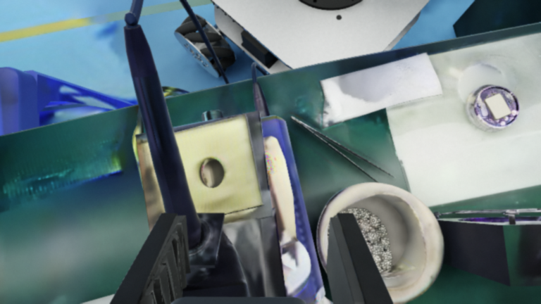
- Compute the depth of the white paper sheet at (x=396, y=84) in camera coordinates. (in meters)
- 0.375 meters.
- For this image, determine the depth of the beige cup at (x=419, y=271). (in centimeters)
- 30.2 centimeters.
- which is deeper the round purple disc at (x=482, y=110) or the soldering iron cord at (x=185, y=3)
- The round purple disc.
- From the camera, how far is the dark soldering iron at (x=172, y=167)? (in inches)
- 6.9 inches.
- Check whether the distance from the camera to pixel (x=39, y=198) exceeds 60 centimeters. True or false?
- False.
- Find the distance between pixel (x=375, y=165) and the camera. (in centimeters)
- 35.9 centimeters.
